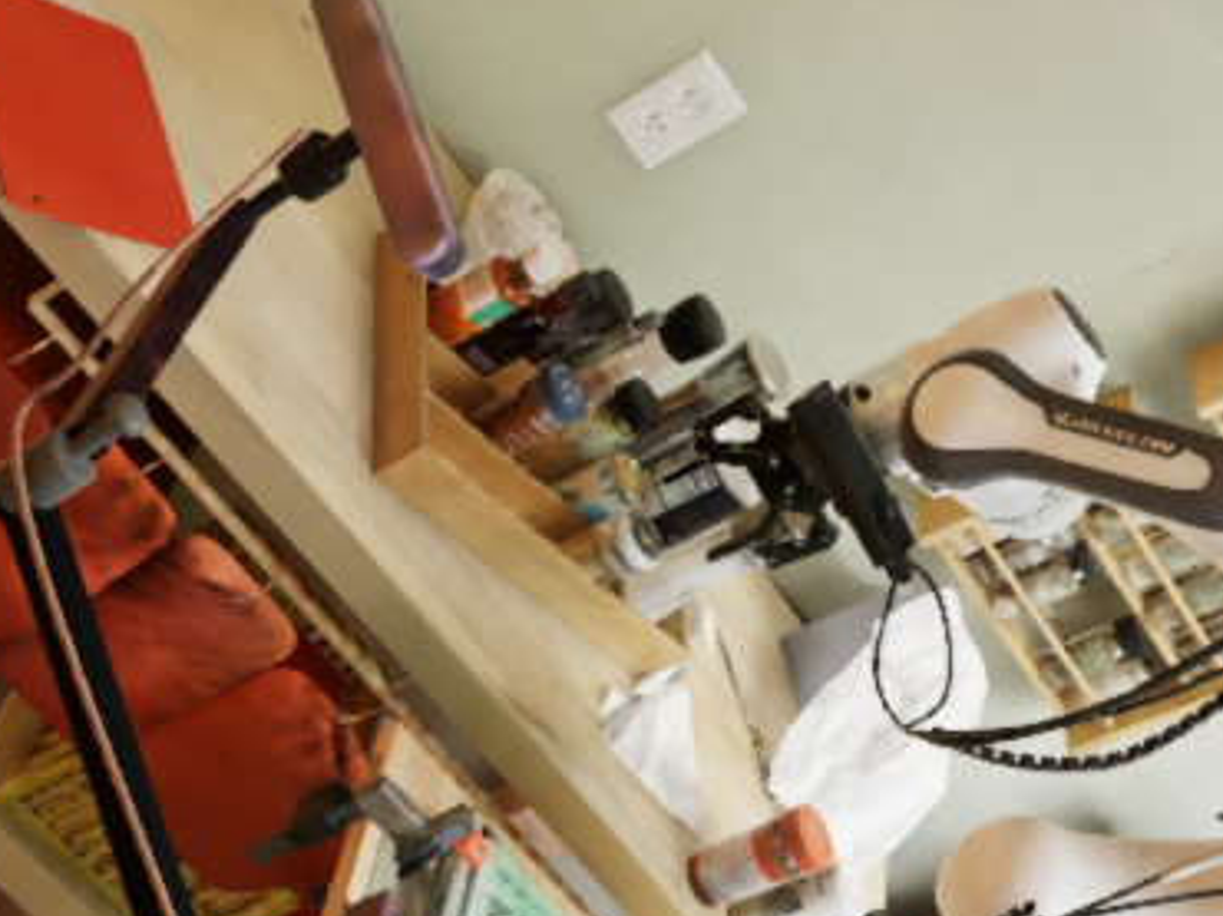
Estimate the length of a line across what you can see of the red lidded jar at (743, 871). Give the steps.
Physical span ≈ 5.2 cm
Endpoints: (730, 836), (753, 895)
Apparent span = √((753 − 730)² + (895 − 836)²) = 63 px
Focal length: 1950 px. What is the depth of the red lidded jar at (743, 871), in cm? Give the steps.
Distance from the camera = focal length × physical span ÷ apparent span = 1950 × 5.2 ÷ 63 = 161.0 cm
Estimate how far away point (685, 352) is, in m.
1.678
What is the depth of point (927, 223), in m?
1.795
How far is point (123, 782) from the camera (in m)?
0.888
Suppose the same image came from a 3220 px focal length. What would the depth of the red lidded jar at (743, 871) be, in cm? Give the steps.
Distance from the camera = focal length × physical span ÷ apparent span = 3220 × 5.2 ÷ 63 = 265.8 cm
